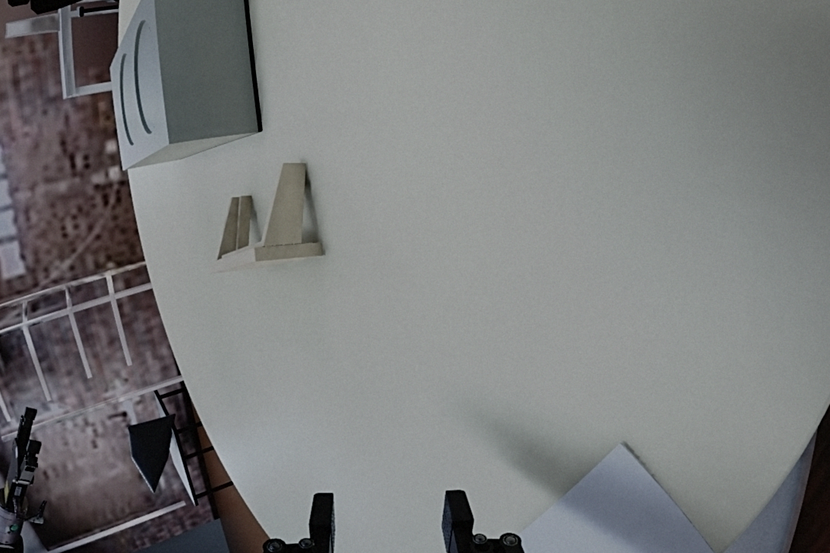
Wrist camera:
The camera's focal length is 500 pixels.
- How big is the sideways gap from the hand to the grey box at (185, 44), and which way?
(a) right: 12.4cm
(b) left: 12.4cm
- b
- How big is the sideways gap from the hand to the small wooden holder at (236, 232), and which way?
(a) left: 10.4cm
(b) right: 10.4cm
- a
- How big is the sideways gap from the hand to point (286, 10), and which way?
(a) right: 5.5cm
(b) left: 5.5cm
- b
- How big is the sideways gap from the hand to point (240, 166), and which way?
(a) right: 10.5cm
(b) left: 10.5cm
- b
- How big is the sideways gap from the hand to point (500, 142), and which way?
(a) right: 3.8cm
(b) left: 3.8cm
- a
